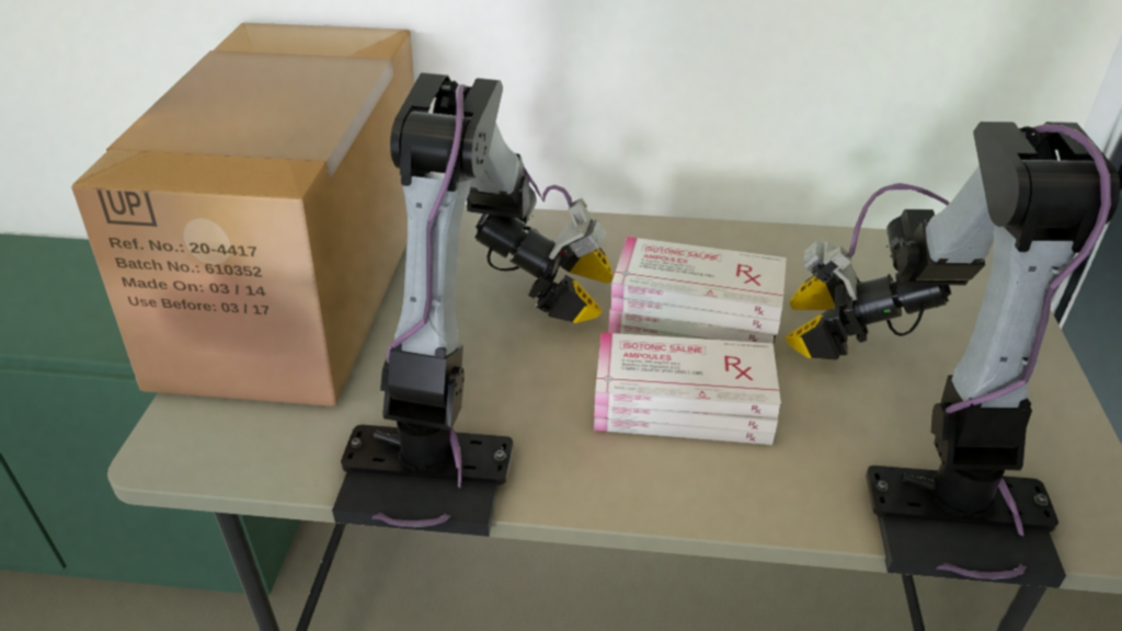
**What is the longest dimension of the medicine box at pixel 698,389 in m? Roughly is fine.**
Looks like 0.22 meters.

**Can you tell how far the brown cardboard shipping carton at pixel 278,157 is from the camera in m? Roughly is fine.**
The depth is 1.05 meters.

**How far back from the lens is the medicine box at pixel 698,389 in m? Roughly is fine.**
Depth: 1.09 meters.

